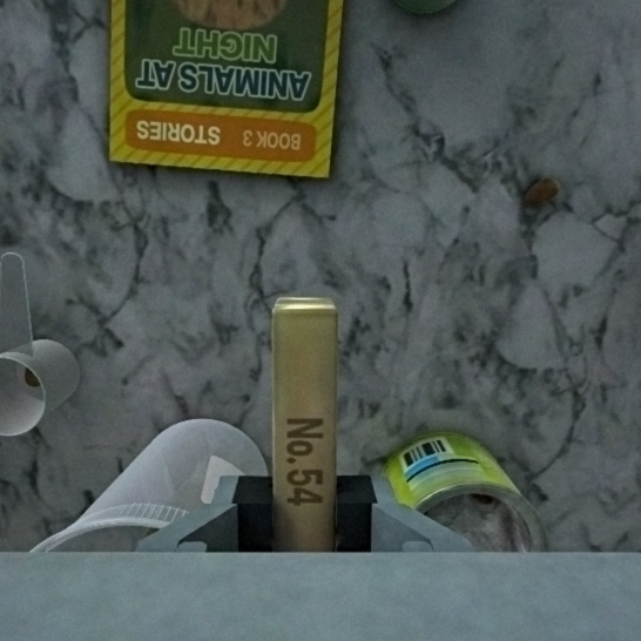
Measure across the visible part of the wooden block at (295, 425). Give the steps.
True span ≈ 1.5 cm
Edge pixels: (272, 425), (336, 425)
Span in the image = 336 − 272 = 64 px
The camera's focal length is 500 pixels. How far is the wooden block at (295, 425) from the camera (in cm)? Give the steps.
Distance = focal length × true span / span in the image = 500 × 1.5 / 64 = 11.7 cm
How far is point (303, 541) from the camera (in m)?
0.123
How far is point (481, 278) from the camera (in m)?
0.312
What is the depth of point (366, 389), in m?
0.325
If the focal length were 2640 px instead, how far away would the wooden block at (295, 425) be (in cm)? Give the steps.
Distance = focal length × true span / span in the image = 2640 × 1.5 / 64 = 61.9 cm
